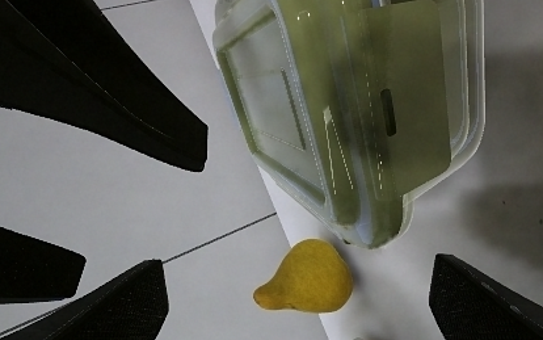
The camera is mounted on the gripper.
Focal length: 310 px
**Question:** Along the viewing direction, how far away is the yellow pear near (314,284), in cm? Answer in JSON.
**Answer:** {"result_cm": 27.5}

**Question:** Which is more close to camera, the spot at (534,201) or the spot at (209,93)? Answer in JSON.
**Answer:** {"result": "spot at (534,201)"}

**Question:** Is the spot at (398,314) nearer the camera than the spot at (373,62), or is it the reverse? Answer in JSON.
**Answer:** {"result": "spot at (373,62)"}

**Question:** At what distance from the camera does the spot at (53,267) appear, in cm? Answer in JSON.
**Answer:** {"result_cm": 16.4}

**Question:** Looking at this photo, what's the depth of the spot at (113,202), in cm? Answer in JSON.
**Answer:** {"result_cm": 54.1}

